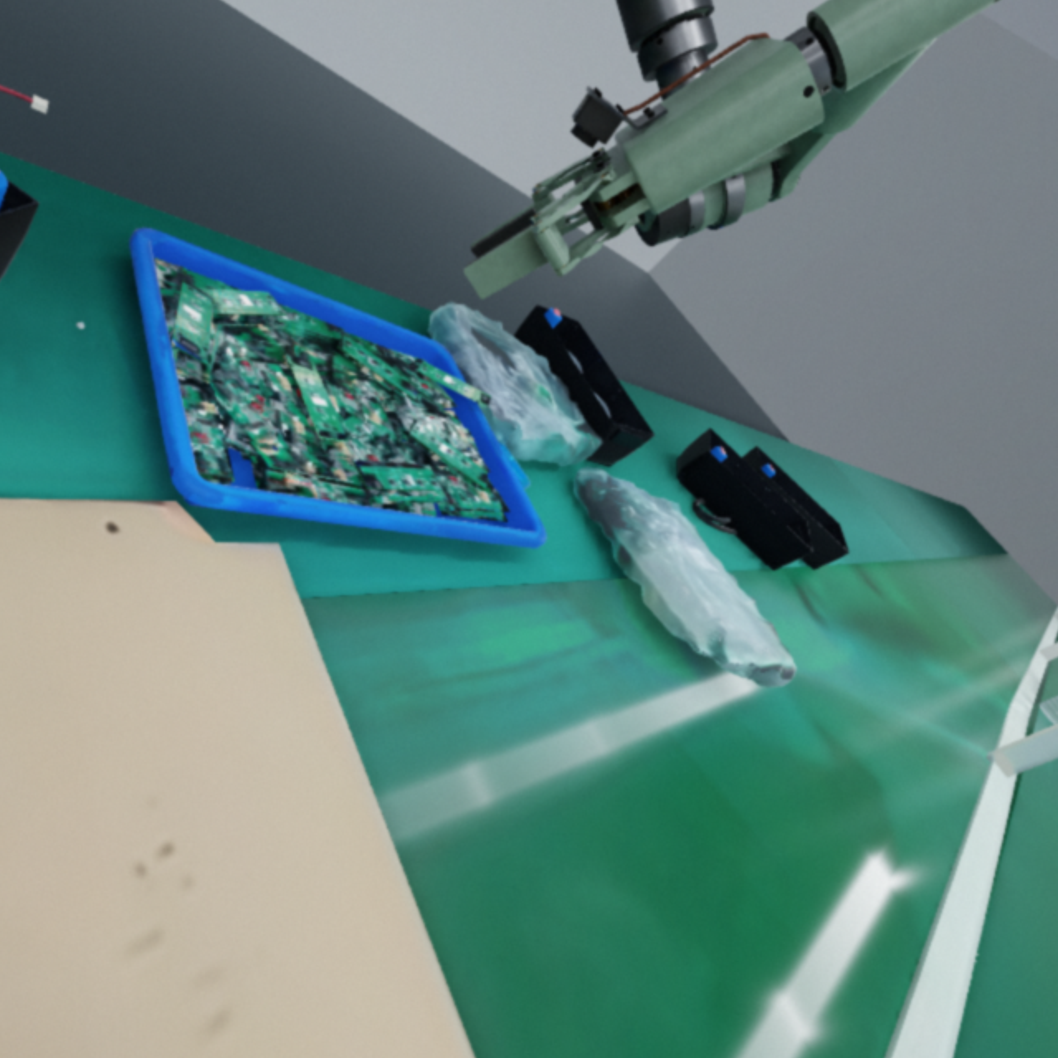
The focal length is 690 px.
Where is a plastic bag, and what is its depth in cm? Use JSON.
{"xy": [655, 559], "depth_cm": 68.7}
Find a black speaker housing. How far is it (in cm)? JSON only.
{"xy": [572, 344], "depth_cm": 98.7}
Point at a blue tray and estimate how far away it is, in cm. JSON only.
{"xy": [258, 501], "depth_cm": 40.9}
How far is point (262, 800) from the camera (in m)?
0.312
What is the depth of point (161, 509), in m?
0.379
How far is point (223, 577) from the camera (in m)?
0.377
